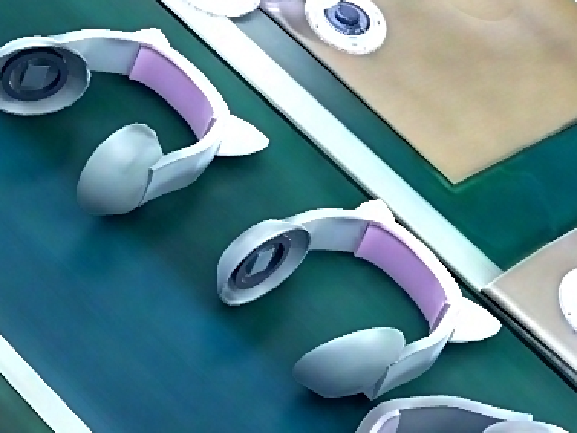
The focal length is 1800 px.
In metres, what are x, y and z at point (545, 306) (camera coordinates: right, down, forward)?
(0.231, 0.081, 1.606)

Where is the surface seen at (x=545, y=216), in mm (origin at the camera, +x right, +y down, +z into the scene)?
(245, 0, 1703)

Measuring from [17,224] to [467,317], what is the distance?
390 millimetres

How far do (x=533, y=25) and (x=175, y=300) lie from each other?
58.8 centimetres

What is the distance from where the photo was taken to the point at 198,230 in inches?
62.49

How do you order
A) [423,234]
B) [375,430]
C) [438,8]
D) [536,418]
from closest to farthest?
[375,430]
[536,418]
[423,234]
[438,8]

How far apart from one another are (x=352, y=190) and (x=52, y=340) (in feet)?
1.136

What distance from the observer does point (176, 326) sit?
1.504m

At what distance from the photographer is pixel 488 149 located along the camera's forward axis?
68.76 inches

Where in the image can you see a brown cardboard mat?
(496, 48)

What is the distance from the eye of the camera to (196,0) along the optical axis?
5.879 ft

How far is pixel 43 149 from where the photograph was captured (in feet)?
5.290

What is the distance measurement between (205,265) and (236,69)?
0.258 m

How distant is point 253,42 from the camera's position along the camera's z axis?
178.0cm

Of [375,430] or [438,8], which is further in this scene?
[438,8]

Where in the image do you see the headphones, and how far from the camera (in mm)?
(251, 253), 1492 mm

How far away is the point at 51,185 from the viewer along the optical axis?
1.583 meters

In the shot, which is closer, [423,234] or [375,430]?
[375,430]

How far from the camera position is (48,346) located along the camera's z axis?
4.783ft
